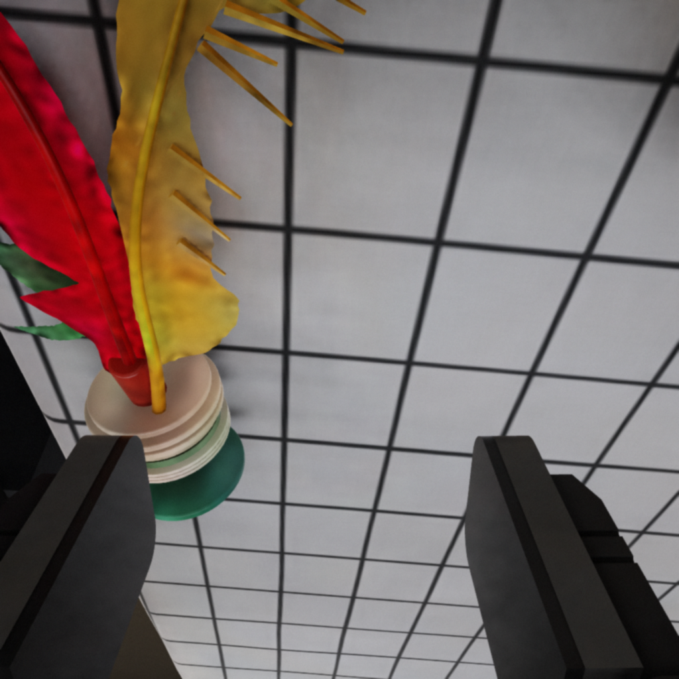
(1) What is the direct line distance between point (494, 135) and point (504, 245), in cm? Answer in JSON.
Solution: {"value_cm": 3.2}
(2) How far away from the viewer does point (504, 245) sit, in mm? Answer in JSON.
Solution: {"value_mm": 163}
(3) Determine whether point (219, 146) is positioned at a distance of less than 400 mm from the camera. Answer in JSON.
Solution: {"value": true}
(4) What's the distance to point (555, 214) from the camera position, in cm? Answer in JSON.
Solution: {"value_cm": 15.6}
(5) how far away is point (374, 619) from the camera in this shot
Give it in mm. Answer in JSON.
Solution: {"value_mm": 362}
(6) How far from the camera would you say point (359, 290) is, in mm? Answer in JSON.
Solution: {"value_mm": 177}
